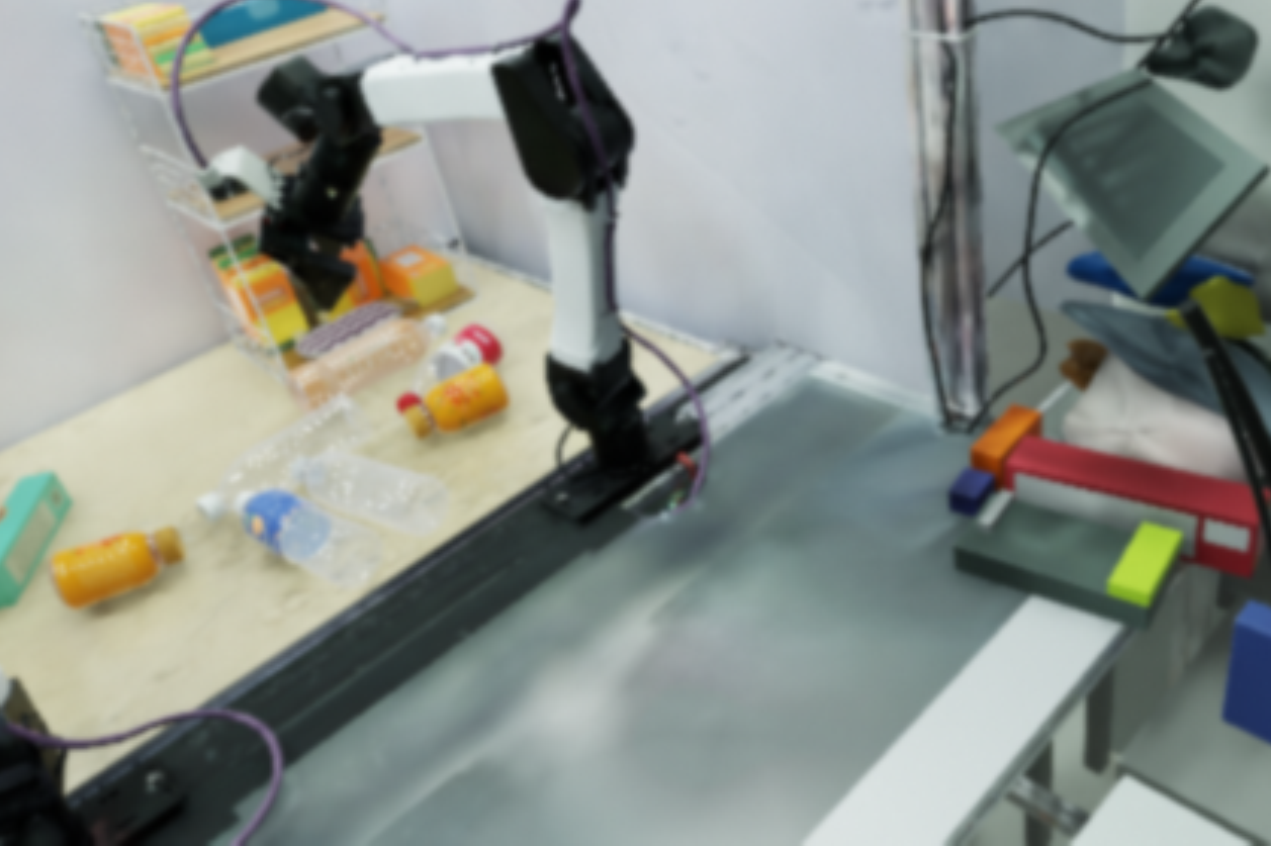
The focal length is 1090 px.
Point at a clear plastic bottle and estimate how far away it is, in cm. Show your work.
Location: (298, 441)
Endpoints: (218, 501), (363, 412)
Size in pixels = sqrt((363 - 218)^2 + (501 - 412)^2) = 170 px
True size: about 18.7 cm
Distance from the camera = focal length * true size / size in pixels = 1090 * 18.7 / 170 = 119.9 cm
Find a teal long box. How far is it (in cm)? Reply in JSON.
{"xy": [13, 526], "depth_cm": 121.4}
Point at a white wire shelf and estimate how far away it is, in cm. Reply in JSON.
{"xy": [219, 210], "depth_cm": 137.5}
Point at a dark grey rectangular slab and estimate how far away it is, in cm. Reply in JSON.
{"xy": [1014, 553], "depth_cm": 96.3}
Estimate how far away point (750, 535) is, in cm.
108.5
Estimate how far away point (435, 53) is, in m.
0.992
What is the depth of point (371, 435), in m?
1.359
